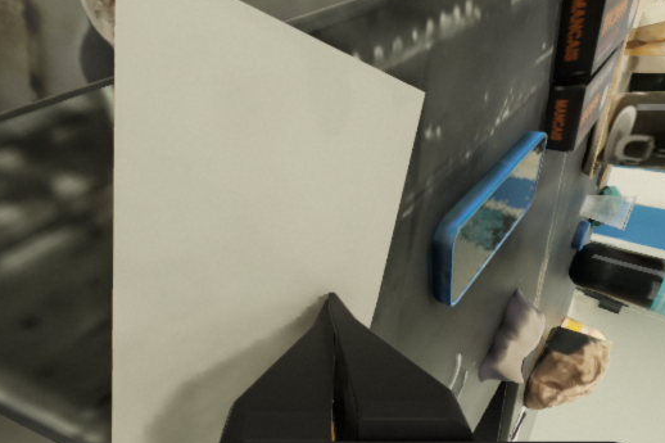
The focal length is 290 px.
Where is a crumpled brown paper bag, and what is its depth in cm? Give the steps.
Location: (578, 356)
Endpoints: (552, 405), (586, 333)
Span in the image = sqrt((586 - 552)^2 + (405 - 333)^2) = 80 px
Physical span: about 19.9 cm
Distance = focal length * physical span / span in the image = 290 * 19.9 / 80 = 72.1 cm
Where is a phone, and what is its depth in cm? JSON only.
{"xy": [476, 236], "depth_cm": 20.3}
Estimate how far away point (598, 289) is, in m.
0.668
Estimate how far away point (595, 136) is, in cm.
41.4
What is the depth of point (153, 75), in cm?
6.5
